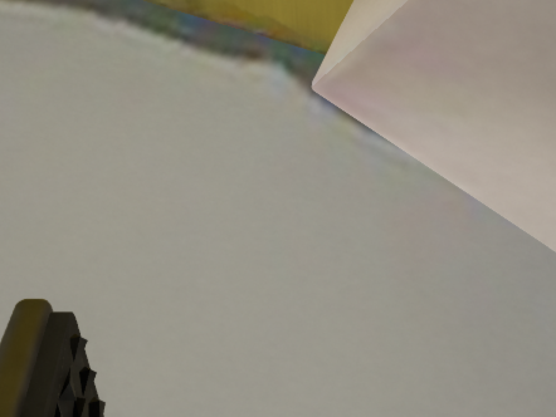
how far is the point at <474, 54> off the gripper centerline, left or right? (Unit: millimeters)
It's 16 mm right.
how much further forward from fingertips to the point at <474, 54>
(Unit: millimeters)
31 mm or so.
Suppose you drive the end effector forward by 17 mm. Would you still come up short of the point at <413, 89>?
Yes.
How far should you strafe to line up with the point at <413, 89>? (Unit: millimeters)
9 mm right, roughly.
